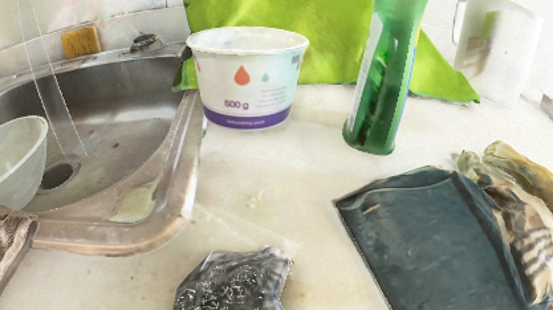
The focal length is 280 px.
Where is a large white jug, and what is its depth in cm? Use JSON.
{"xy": [493, 52], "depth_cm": 31.8}
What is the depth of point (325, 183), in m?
0.208
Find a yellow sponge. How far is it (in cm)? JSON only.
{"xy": [73, 48], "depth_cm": 55.3}
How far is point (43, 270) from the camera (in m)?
0.146
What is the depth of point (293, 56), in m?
0.220
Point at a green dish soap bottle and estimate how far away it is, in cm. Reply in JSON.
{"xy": [402, 23], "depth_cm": 15.7}
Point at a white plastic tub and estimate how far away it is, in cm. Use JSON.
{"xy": [243, 65], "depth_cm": 21.1}
